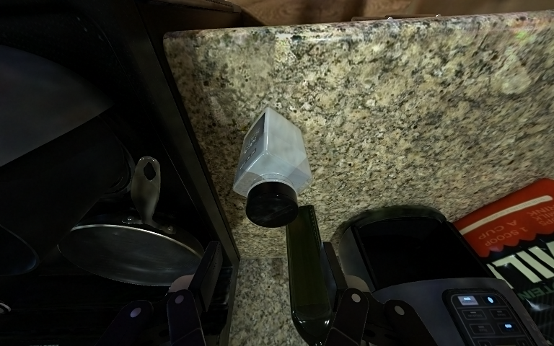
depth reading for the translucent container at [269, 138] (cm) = 20.9
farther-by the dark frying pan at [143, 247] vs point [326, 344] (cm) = 35.5
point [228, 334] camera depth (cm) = 45.4
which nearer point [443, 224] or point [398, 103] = point [398, 103]
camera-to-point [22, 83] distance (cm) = 15.2
